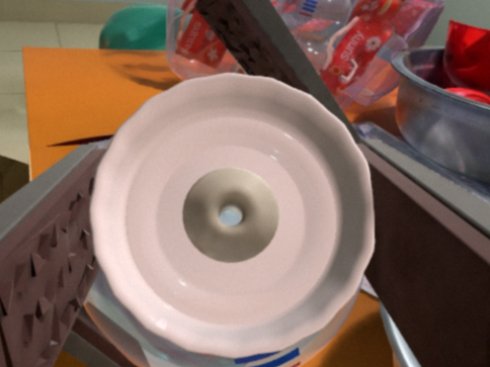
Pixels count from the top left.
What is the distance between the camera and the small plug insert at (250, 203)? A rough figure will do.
around 8 centimetres

